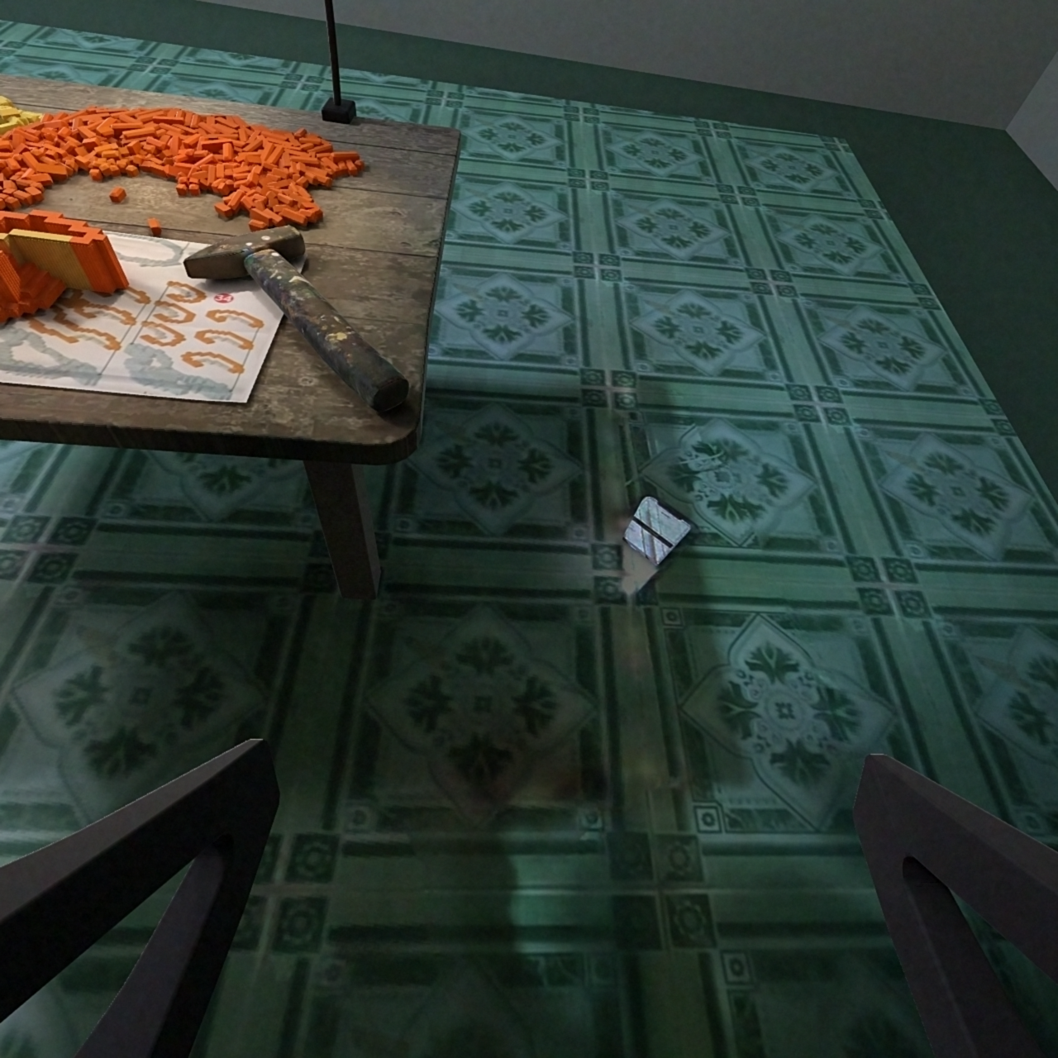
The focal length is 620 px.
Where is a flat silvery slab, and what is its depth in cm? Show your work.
Location: (651, 523)
Edges: (634, 515), (674, 546)
Apparent size = √((674 - 634)² + (546 - 515)²) = 51 px
Physical size ≈ 6.6 cm
Distance = focal length · physical size / apparent size = 620 · 6.6 / 51 = 80.2 cm
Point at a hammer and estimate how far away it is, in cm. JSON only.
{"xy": [351, 347], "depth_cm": 43.4}
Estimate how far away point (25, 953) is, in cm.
6.0
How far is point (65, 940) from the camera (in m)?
0.065
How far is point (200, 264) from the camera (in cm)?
47.9
